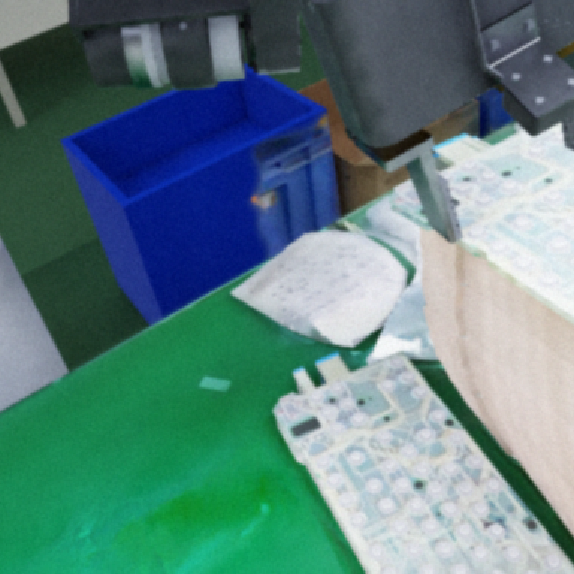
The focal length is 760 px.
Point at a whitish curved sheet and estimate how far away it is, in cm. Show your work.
Position in the image: (301, 269)
Edge pixels: (278, 290), (348, 283)
Size in the image = √((348 - 278)² + (290 - 283)²) = 70 px
True size ≈ 7.0 cm
Distance from the camera = focal length × true size / size in the image = 760 × 7.0 / 70 = 76.0 cm
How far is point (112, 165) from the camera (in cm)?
187.5
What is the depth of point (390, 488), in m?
0.571
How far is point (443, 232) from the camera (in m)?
0.402
